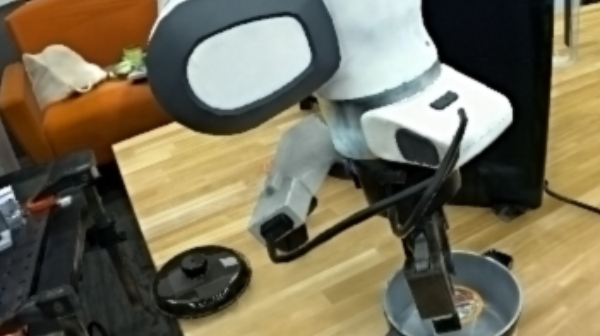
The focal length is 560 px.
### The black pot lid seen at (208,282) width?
about 12.1 cm

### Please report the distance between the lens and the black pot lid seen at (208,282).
about 59.6 cm

